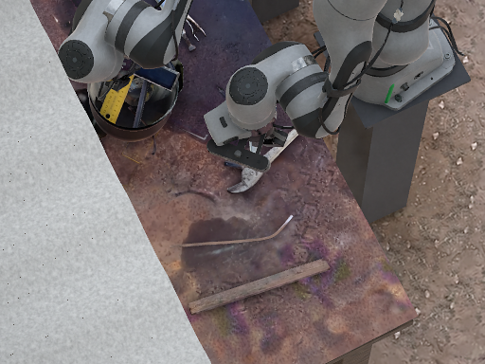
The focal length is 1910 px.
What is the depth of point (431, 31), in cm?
375.1
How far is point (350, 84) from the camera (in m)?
3.307
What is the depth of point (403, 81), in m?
3.718
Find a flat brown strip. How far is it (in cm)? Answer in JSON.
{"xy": [319, 268], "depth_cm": 366.0}
